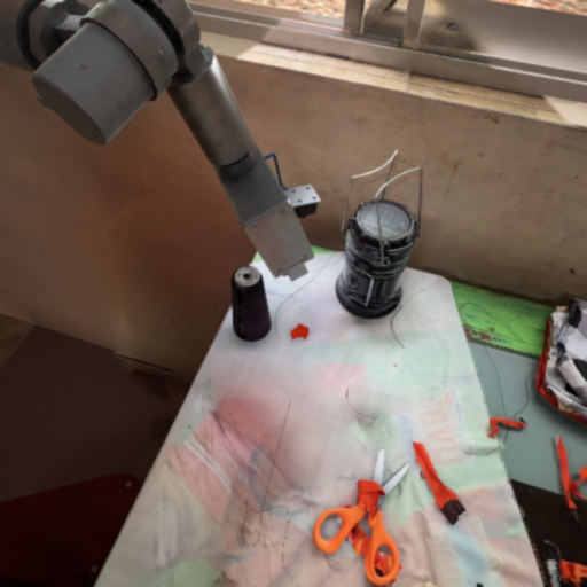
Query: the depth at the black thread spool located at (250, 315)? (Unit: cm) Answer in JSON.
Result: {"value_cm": 59.3}
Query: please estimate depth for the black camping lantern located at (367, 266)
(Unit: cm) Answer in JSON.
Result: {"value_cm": 58.8}
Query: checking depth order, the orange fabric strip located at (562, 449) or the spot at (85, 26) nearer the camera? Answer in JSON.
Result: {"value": "spot at (85, 26)"}
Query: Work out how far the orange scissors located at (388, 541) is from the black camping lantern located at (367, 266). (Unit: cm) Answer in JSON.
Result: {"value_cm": 30.1}
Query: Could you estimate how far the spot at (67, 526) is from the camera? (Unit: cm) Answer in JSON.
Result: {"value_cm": 95.9}
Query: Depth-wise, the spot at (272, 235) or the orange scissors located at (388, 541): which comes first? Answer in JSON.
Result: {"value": "spot at (272, 235)"}
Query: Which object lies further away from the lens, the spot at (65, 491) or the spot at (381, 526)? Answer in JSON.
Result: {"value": "spot at (65, 491)"}
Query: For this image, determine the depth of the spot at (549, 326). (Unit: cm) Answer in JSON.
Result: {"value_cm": 64.9}
